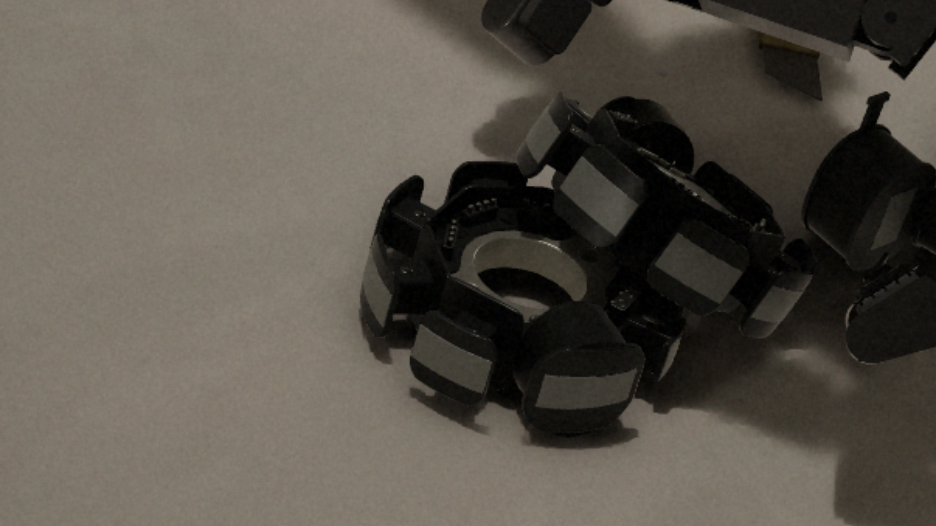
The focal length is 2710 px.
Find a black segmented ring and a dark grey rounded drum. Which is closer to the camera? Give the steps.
Black segmented ring: at (702, 236), depth ≈ 67.8 cm
Dark grey rounded drum: at (880, 185), depth ≈ 74.7 cm
Compare the depths: 67.8 < 74.7
Closer: black segmented ring
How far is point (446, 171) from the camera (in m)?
0.757
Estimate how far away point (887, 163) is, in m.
0.752
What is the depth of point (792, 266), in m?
0.726
